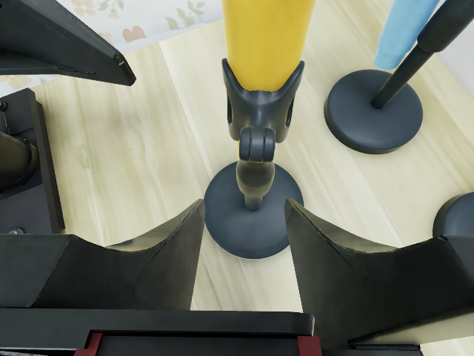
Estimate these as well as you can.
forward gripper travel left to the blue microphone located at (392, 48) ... 14.4 cm
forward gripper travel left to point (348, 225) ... 4.5 cm
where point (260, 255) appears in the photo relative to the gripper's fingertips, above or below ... Below
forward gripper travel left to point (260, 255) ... 1.0 cm
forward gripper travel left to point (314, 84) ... 21.8 cm
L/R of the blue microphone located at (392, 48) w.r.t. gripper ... Right
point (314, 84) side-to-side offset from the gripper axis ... 9.7 cm right
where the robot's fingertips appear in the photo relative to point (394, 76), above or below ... Below
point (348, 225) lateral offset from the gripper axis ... 12.0 cm right
